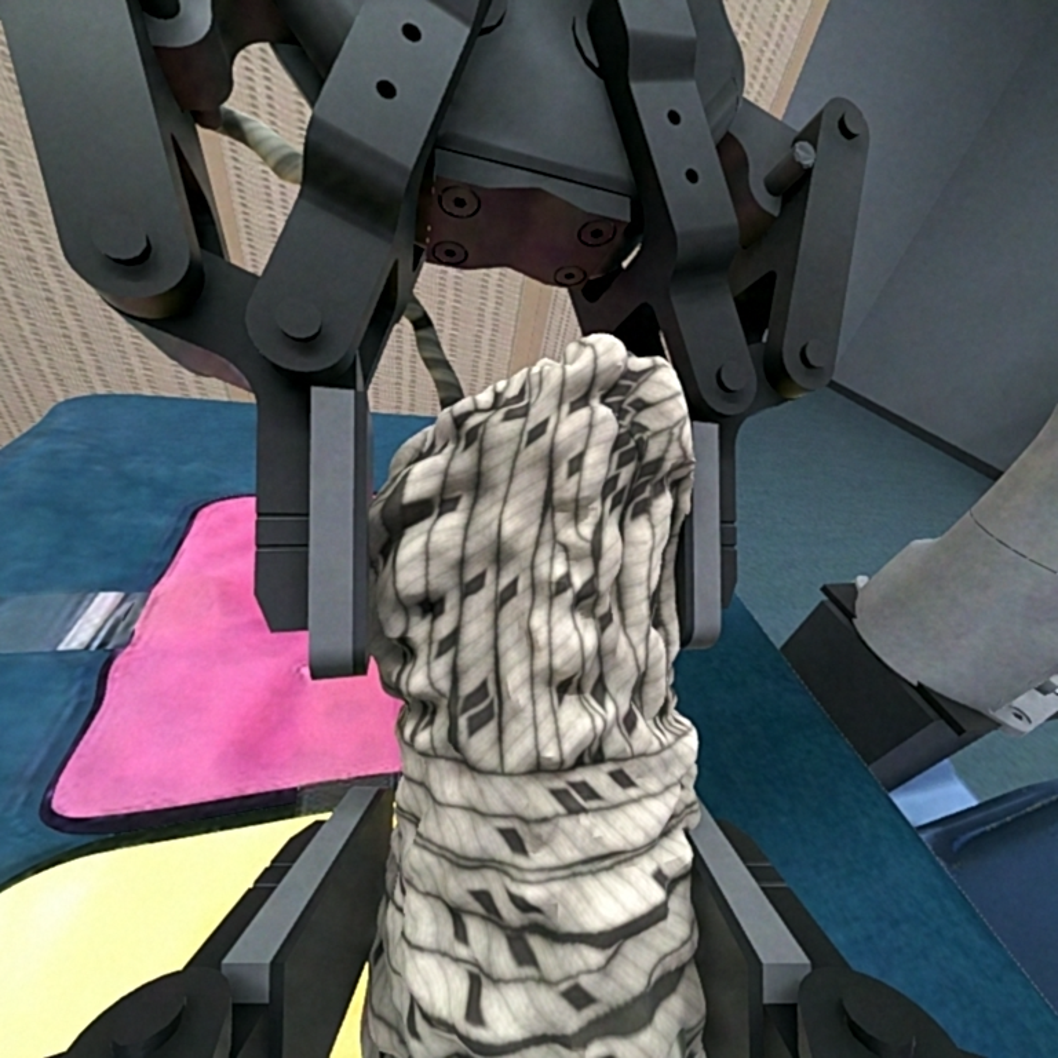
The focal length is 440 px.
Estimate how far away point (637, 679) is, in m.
0.07
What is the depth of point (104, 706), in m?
0.27
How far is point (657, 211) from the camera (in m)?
0.07
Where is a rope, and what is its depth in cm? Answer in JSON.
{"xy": [537, 794], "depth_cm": 5.8}
